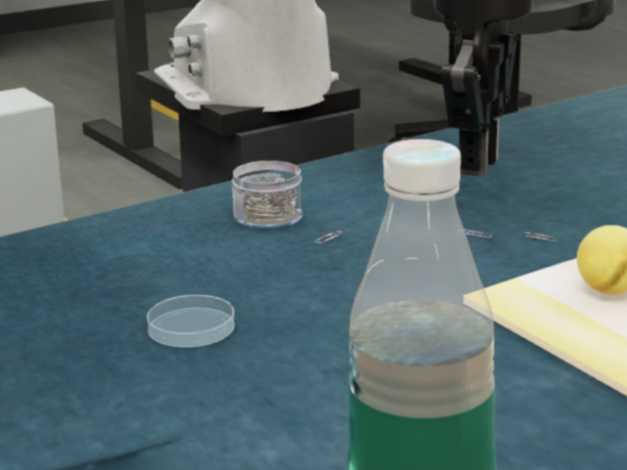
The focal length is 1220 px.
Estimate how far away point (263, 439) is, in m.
0.706
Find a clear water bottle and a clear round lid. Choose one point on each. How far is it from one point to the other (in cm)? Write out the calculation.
Clear water bottle: at (440, 380), depth ≈ 49.8 cm
Clear round lid: at (166, 318), depth ≈ 84.9 cm
Gap in the image plane ≈ 16.8 cm
Depth gap = 84.9 - 49.8 = 35.1 cm
Straight-line distance = sqrt(gap in the image plane^2 + depth gap^2) = sqrt(16.8^2 + 35.1^2) = 38.9 cm
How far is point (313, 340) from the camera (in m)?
0.822
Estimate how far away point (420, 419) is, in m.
0.503
